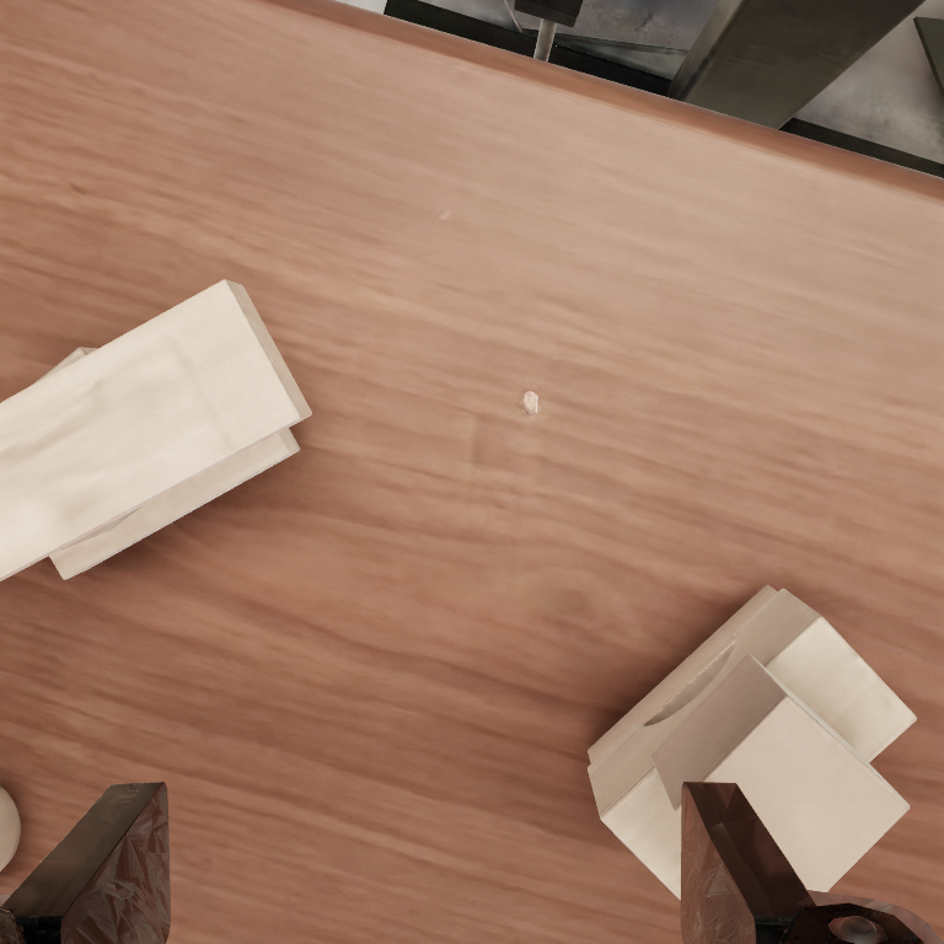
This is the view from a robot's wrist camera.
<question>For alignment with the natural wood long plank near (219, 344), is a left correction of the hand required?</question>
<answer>Yes.</answer>
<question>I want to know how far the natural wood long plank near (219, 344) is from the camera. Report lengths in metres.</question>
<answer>0.197 meters.</answer>
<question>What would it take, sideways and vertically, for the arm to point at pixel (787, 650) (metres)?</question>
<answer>Right: 0.070 meters, then up: 0.008 meters.</answer>
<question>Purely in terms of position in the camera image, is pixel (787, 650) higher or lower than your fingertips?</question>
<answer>Higher.</answer>
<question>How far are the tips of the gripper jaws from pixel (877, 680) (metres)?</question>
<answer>0.111 meters.</answer>
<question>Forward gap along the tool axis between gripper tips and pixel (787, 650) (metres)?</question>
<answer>0.067 meters.</answer>
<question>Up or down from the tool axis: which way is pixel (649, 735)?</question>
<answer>Down.</answer>
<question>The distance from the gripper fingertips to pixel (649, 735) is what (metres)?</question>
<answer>0.096 meters.</answer>
